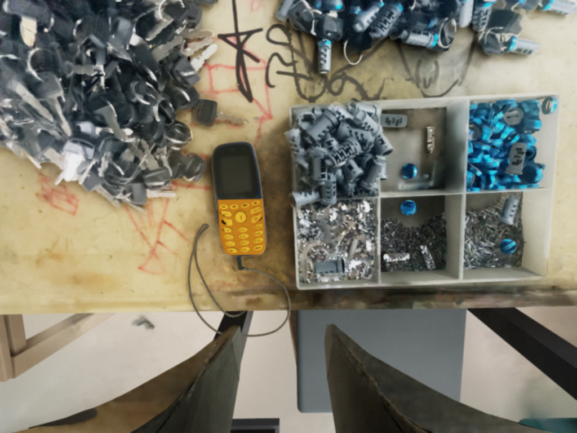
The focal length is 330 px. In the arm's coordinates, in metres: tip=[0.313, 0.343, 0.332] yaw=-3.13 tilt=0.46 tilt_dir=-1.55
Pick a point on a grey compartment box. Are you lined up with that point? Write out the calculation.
Grey compartment box: at (452, 121)
Going straight down, the gripper lands at: (287, 213)
Error right in the image: about 0.167 m
Error up in the image: about 0.096 m
Image right, in the arm's axes = (cos(yaw), sin(yaw)) = (cos(-3.13), sin(-3.13)) = (-1.000, -0.012)
Image up, in the arm's axes = (-sin(yaw), cos(yaw)) = (0.012, -1.000)
Move = error right * image right + error up * image up = 0.167 * (-1.000, -0.012) + 0.096 * (0.012, -1.000) = (-0.166, -0.098) m
Goal = tip + move = (0.313, 0.343) + (-0.166, -0.098) = (0.147, 0.245) m
Length of the move = sqrt((-0.166)^2 + (-0.098)^2) = 0.193 m
Lined up (within 0.02 m)? 0.193 >= 0.02, so no
